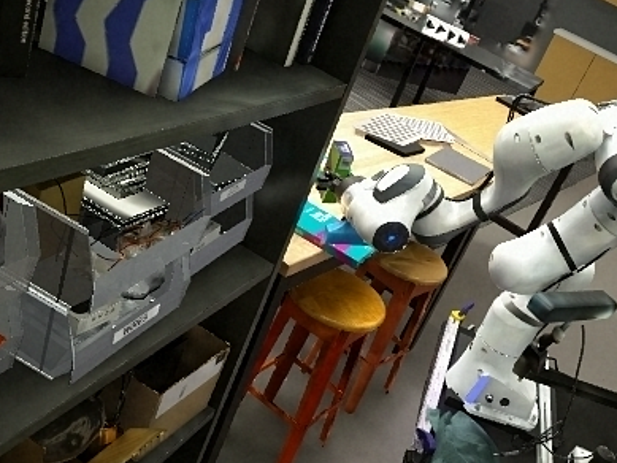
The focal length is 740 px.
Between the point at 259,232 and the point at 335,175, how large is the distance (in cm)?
23.9

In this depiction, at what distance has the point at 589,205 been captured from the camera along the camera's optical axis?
52.17 inches

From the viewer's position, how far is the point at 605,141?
1216 millimetres

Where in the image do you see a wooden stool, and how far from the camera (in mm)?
(411, 268), 2658 mm

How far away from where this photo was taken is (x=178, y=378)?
162.8cm

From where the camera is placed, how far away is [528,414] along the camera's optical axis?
156.0 cm

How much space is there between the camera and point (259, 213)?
143.3 centimetres

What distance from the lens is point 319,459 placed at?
2.592m

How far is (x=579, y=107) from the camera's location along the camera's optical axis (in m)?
1.196

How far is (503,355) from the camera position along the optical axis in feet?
4.974

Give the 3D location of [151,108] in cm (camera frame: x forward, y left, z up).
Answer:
(87.6, 17.9, 14.1)

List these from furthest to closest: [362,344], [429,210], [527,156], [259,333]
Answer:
[362,344], [259,333], [429,210], [527,156]

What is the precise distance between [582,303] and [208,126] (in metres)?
0.551

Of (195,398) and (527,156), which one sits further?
(195,398)

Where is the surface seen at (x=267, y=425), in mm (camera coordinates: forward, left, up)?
(2649, 147, -700)

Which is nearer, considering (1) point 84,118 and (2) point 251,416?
(1) point 84,118

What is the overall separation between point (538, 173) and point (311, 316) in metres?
1.077

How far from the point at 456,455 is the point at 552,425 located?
321 millimetres
